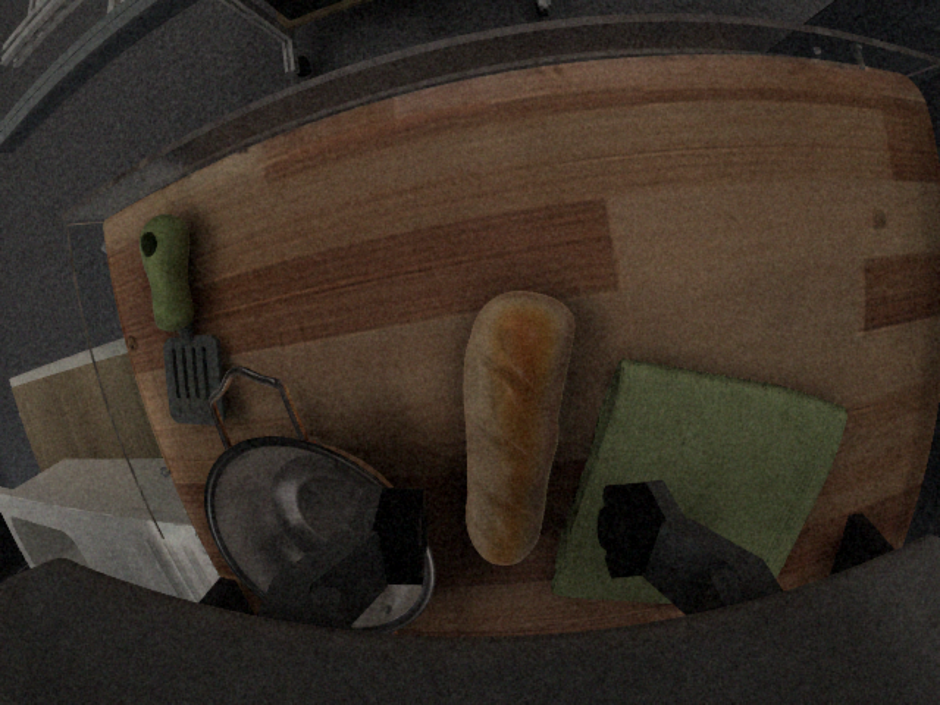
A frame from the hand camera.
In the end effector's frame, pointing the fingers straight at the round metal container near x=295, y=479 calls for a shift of 0.09 m left and 0.04 m down.
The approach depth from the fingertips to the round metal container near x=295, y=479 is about 0.06 m.
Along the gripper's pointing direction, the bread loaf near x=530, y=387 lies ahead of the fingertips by 0.03 m.
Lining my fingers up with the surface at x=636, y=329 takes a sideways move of 0.05 m right.
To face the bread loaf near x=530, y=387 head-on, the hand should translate 0.01 m right and 0.02 m up.
